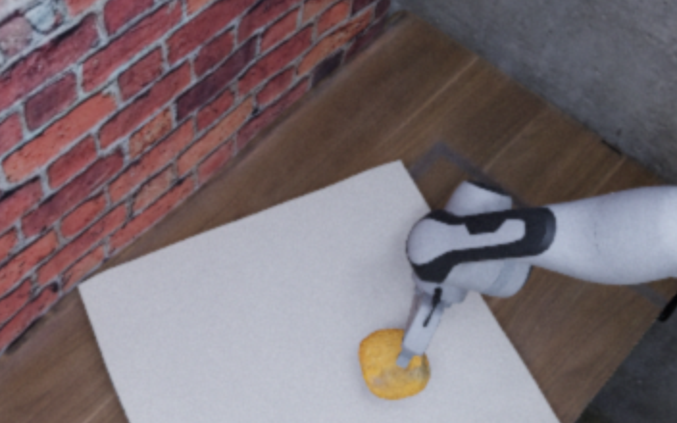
1. Along the viewing direction, how far away is point (614, 108)? Give it in m. Use a full sentence.
In this image, the depth of point (614, 108) is roughly 1.9 m.
2. Along the viewing direction, how far away is point (645, 93)? Give it in m. Use a full sentence.
The camera's distance to point (645, 93) comes out to 1.8 m.
3. i need the depth for point (529, 220)
Give it in m. Use a full sentence.
The distance from the camera to point (529, 220) is 1.2 m.
4. Which lies at a shorter distance from the camera: point (527, 268) or point (554, 162)? Use a full sentence.
For point (527, 268) versus point (554, 162), closer to the camera is point (527, 268).
